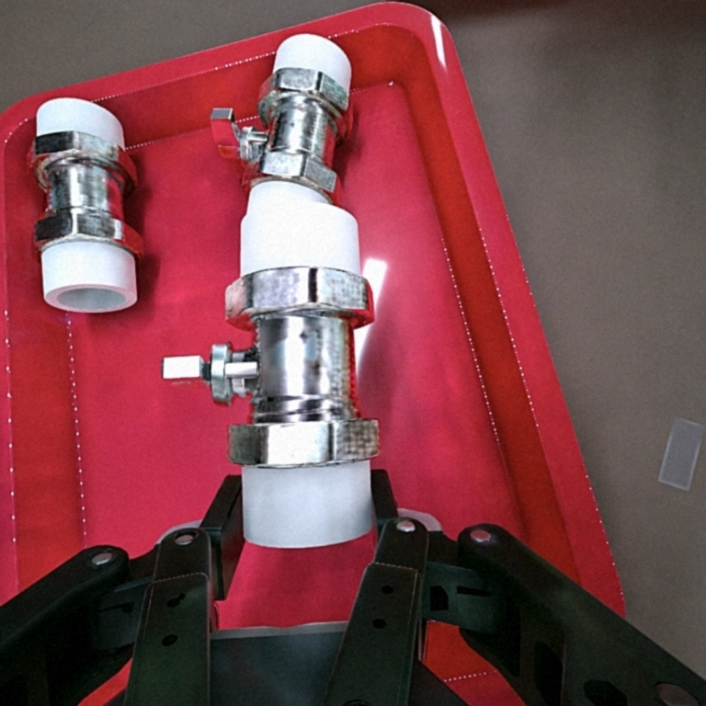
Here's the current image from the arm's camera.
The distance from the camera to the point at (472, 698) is 0.170 meters.
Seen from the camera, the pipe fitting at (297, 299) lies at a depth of 0.127 meters.
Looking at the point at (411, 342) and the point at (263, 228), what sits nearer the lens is the point at (263, 228).
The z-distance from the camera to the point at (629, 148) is 0.241 meters.
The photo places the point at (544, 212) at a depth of 0.239 meters.
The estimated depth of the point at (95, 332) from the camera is 0.247 meters.
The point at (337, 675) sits 0.067 meters from the camera.
